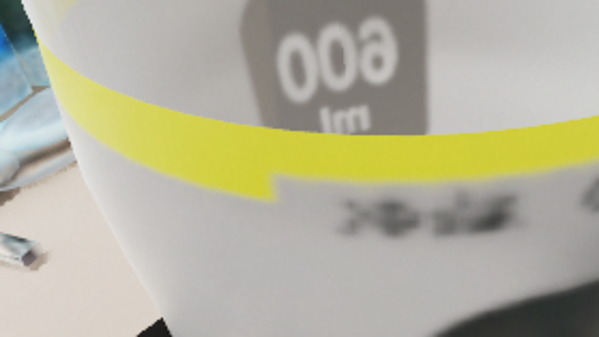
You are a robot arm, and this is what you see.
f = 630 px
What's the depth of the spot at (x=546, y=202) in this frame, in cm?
3.7 cm.

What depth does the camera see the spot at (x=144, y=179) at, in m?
0.047 m.

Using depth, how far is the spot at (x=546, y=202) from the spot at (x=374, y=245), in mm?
11 mm.

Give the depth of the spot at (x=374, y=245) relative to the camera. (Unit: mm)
40 mm.

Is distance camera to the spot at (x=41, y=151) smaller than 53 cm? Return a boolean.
True

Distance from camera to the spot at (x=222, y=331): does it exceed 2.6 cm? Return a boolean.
True

